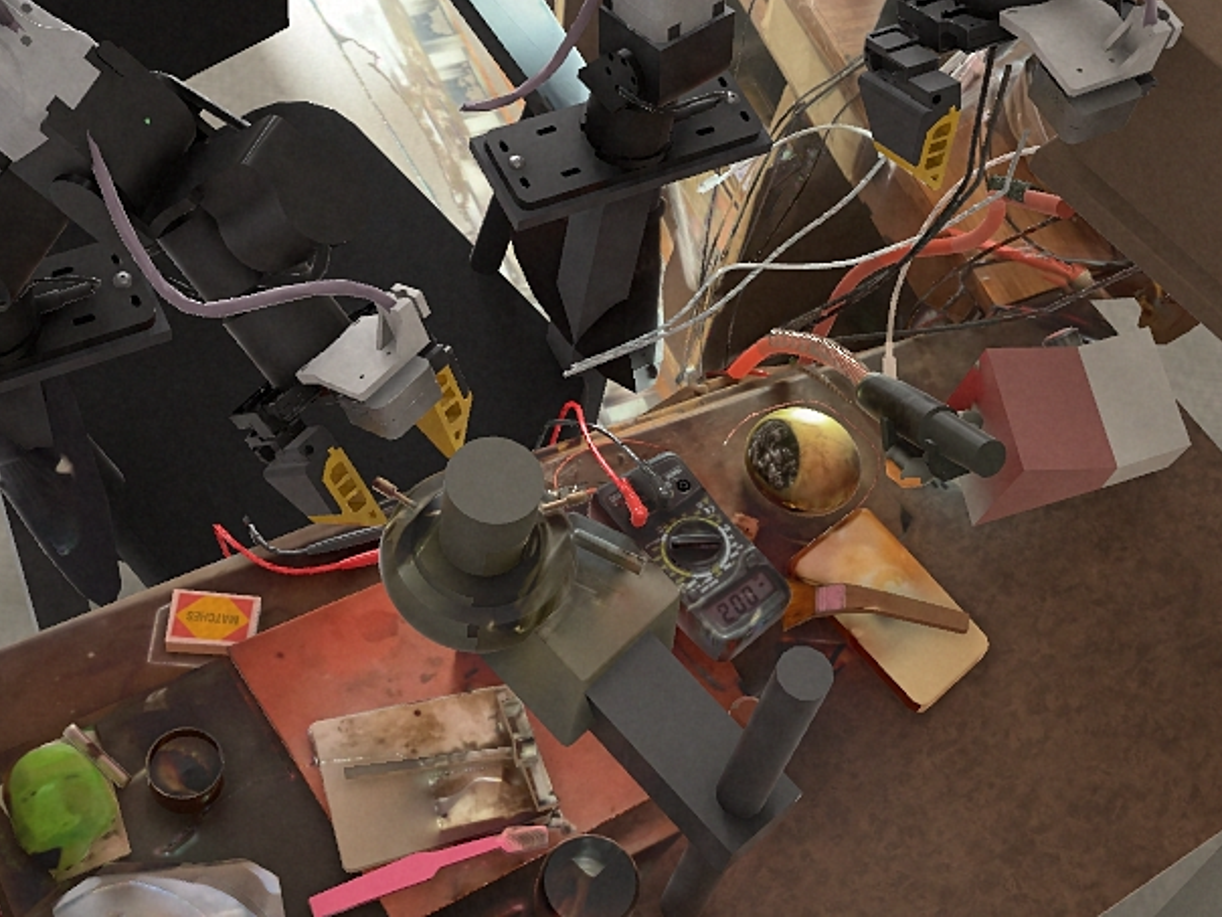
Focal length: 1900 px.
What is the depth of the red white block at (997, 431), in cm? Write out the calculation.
True size: about 18.9 cm
Endpoints: (886, 465), (1169, 380)
Apparent size = sqrt((1169 - 886)^2 + (465 - 380)^2) = 295 px
Distance from the camera = focal length * true size / apparent size = 1900 * 18.9 / 295 = 121.7 cm
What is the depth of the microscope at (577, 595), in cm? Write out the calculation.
True size: about 24.5 cm
Endpoints: (453, 453), (777, 823)
Apparent size = sqrt((777 - 453)^2 + (823 - 453)^2) = 492 px
Distance from the camera = focal length * true size / apparent size = 1900 * 24.5 / 492 = 94.6 cm
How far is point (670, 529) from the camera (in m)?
1.18
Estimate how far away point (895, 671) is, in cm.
119.5
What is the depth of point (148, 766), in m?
1.05
